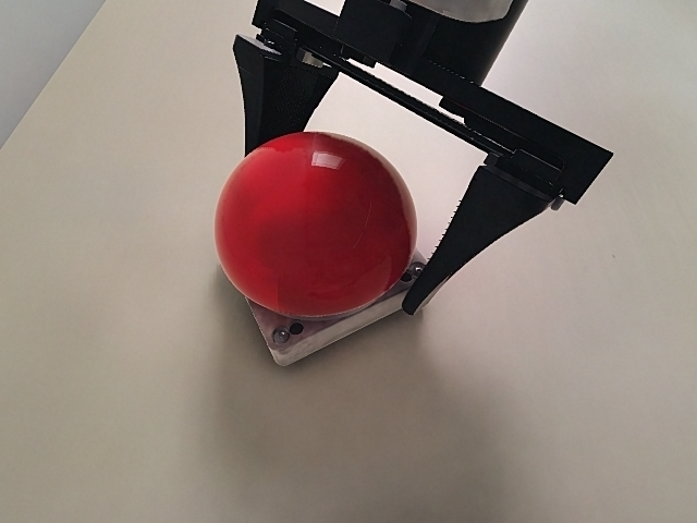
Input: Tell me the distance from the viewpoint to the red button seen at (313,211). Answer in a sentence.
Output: The red button seen at (313,211) sits 15 centimetres from the camera.
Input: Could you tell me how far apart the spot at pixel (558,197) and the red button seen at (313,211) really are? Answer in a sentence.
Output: Taking depth into account, the spot at pixel (558,197) and the red button seen at (313,211) are 9 centimetres apart.
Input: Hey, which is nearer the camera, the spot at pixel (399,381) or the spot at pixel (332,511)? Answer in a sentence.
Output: Of the spot at pixel (399,381) and the spot at pixel (332,511), the lower depth value goes to the spot at pixel (332,511).
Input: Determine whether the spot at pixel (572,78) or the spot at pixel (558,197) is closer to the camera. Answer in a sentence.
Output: Between the spot at pixel (572,78) and the spot at pixel (558,197), the one more in the foreground is the spot at pixel (558,197).
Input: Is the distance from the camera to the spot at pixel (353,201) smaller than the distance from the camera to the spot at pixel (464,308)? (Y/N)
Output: Y
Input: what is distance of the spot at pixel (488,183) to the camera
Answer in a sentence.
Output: From the lens, the spot at pixel (488,183) is about 13 centimetres away.
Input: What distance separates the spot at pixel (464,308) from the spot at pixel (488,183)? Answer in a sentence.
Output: Measured point to point, the spot at pixel (464,308) and the spot at pixel (488,183) are 9 centimetres apart.
